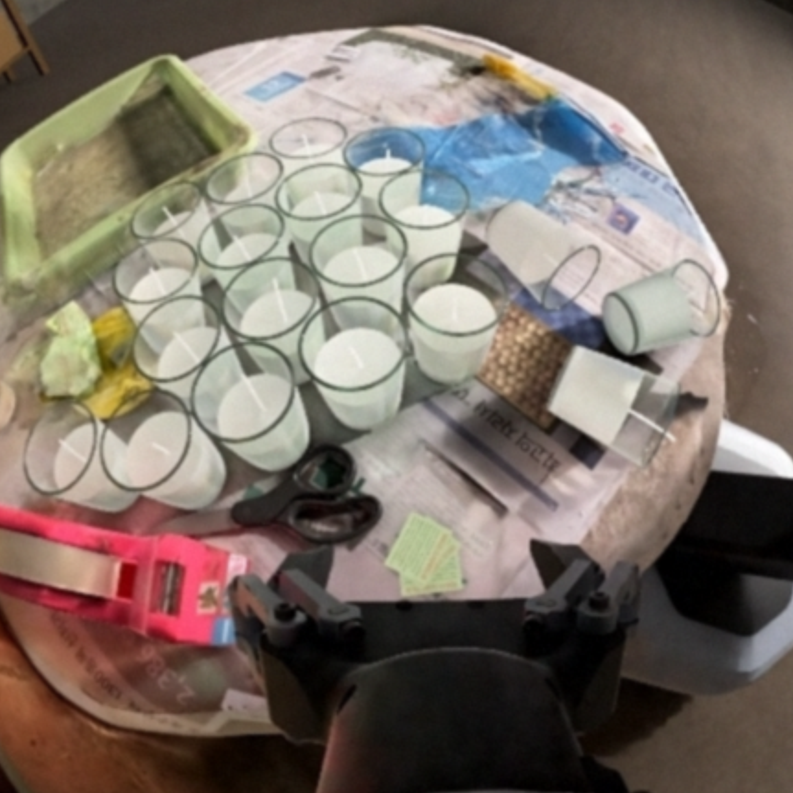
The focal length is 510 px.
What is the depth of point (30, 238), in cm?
44.9
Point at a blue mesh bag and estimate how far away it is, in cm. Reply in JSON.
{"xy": [516, 144], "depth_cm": 48.5}
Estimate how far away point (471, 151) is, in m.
0.480
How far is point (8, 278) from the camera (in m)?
0.370
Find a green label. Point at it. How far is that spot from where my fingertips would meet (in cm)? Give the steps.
Where the fingertips would meet: pixel (431, 544), depth ~ 23.2 cm
Green label: pixel (416, 538), depth ~ 34.4 cm
Ahead = object depth - fingertip depth = 34.4 - 23.2 = 11.2 cm
Right of the fingertips ~ -0.5 cm
Down from the fingertips ~ 1.6 cm
Total distance = sqrt(ahead**2 + right**2 + down**2) = sqrt(11.2**2 + (-0.5)**2 + 1.6**2) = 11.3 cm
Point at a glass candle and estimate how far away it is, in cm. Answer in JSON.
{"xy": [630, 313], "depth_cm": 35.1}
